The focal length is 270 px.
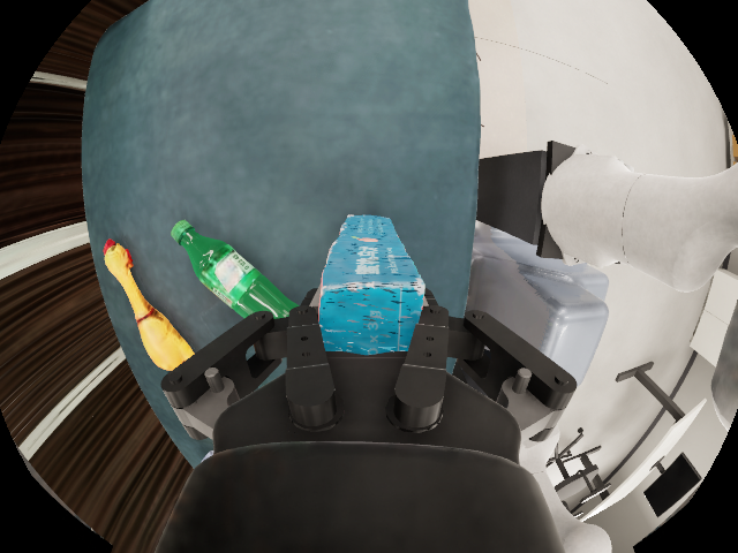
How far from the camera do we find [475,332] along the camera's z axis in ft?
0.331

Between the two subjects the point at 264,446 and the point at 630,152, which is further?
the point at 630,152

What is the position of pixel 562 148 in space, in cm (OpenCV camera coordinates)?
(27.1, -18.0, 28.1)

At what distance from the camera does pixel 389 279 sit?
11.4 cm

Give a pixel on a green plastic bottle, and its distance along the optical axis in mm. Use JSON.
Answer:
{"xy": [253, 285], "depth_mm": 314}

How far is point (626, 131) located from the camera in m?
0.845

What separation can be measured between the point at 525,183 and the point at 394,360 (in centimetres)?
39.5

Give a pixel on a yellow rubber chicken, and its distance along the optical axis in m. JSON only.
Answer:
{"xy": [166, 355], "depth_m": 0.353}

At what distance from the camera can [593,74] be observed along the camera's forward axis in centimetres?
75.9

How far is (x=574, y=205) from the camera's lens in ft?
0.840

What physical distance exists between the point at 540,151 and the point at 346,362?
0.389 m

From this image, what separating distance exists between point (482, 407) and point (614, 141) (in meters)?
1.682

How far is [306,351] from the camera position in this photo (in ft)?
0.259

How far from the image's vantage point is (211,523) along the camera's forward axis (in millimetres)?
17

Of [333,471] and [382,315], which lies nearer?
[333,471]

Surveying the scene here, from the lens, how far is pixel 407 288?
0.362 ft

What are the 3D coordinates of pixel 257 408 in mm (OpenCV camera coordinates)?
(-30, 36, 63)

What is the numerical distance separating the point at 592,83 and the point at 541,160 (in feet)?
4.287

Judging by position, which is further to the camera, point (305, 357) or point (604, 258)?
point (604, 258)
